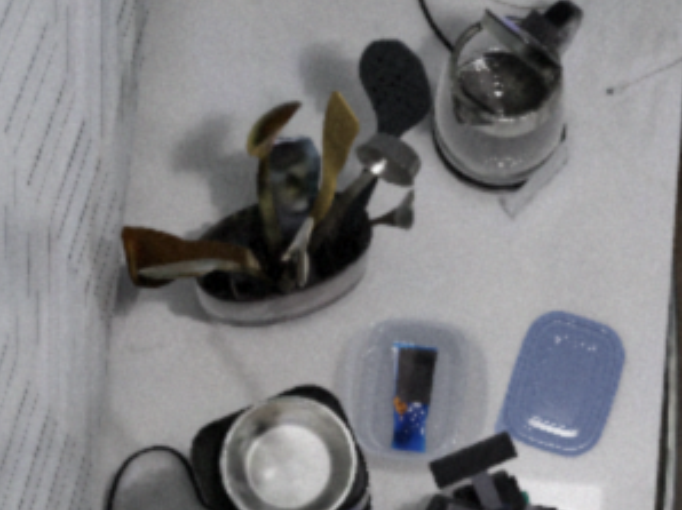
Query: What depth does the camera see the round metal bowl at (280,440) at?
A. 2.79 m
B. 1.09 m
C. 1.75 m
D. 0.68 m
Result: A
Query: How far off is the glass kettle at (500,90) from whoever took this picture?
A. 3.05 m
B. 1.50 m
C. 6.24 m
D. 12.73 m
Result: A
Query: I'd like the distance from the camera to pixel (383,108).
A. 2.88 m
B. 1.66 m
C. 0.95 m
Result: A
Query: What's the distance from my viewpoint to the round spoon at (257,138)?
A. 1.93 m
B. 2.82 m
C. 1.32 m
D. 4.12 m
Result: B
